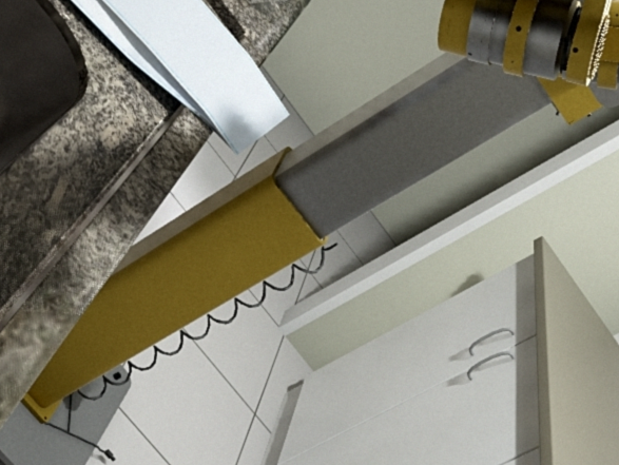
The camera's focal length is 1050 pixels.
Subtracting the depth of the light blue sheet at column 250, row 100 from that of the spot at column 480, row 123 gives 1 foot.
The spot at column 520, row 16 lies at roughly 3 feet from the camera.
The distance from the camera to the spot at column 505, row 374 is 8 feet.
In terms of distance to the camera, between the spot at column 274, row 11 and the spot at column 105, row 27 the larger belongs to the spot at column 274, row 11.
